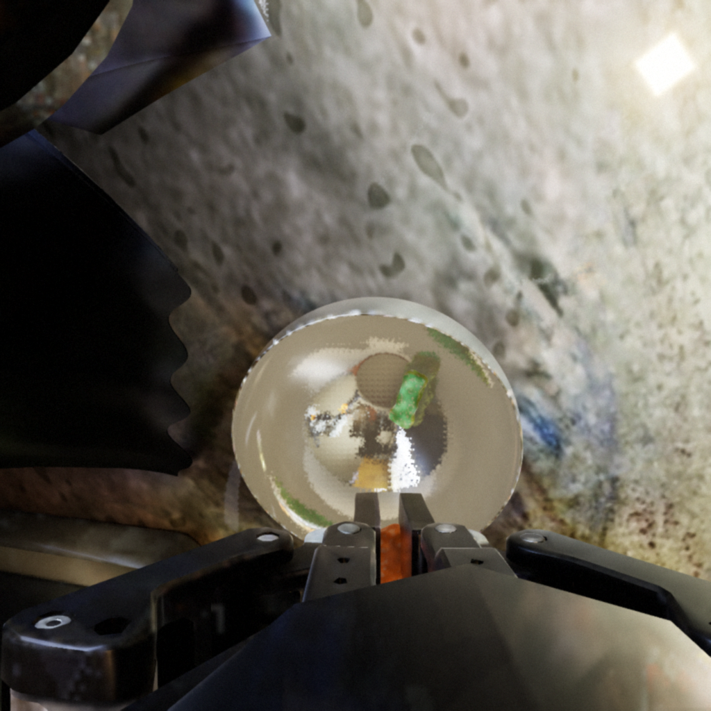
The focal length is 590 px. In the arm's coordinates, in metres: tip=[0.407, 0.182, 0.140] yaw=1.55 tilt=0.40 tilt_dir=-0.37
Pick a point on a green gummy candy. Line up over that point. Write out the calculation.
Green gummy candy: at (410, 396)
Going straight down, the gripper lands at: (411, 359)
Gap right in the picture ≈ 0.001 m
Gap up in the picture ≈ -0.015 m
Picture right, in the arm's axes = (cos(yaw), sin(yaw)) = (cos(1.55), sin(1.55)) = (0.021, 1.000)
Picture up, in the arm's axes = (-sin(yaw), cos(yaw)) = (-1.000, 0.021)
Move = gap right * picture right + gap up * picture up = 0.001 * (0.021, 1.000) + (-0.015) * (-1.000, 0.021) = (0.015, 0.001) m
Goal = tip + move = (0.407, 0.182) + (0.015, 0.001) = (0.422, 0.183) m
Distance to move = sqrt(0.015^2 + 0.001^2) = 0.015 m
Lined up already (within 0.02 m)? 0.015 < 0.02, so yes
